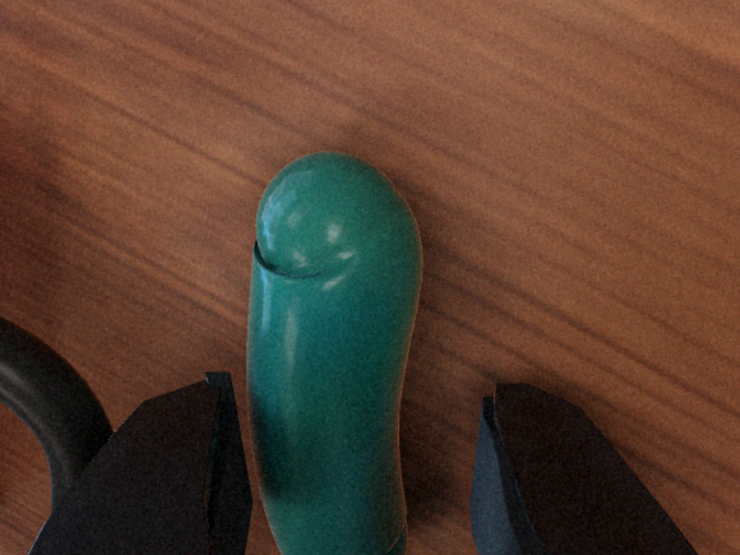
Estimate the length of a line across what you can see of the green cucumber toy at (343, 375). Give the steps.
True size ≈ 2.1 cm
Endpoints: (246, 371), (404, 379)
Apparent size = √((404 − 246)² + (379 − 371)²) = 158 px
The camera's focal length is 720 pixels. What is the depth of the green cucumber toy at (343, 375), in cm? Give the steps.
Distance = focal length × true size / apparent size = 720 × 2.1 / 158 = 9.6 cm
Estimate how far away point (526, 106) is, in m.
0.083
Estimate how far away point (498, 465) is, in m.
0.079
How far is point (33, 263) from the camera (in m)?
0.131
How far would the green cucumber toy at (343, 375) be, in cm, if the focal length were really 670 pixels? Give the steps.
Distance = focal length × true size / apparent size = 670 × 2.1 / 158 = 8.9 cm
